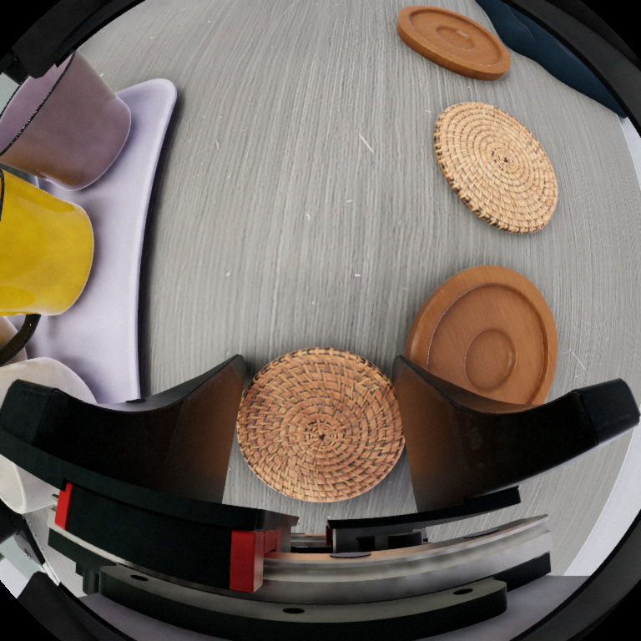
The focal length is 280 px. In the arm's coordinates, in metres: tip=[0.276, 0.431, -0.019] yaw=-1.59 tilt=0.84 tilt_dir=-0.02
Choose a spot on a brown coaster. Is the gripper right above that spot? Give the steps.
Brown coaster: pixel (456, 43)
Spot straight below the gripper: (316, 350)
Error right in the image ≈ 0.123 m
Error up in the image ≈ 0.257 m
Image right, in the arm's axes = (cos(yaw), sin(yaw)) = (cos(-1.59), sin(-1.59)) = (-0.019, -1.000)
Image up, in the arm's axes = (-sin(yaw), cos(yaw)) = (1.000, -0.019)
Move = error right × image right + error up × image up = 0.123 × (-0.019, -1.000) + 0.257 × (1.000, -0.019) = (0.255, -0.128) m
New position = tip + move = (0.276, 0.431) + (0.255, -0.128) = (0.531, 0.303) m
Length of the move = √(0.255² + (-0.128)²) = 0.285 m
Lined up (within 0.02 m)? 0.285 ≥ 0.02, so no
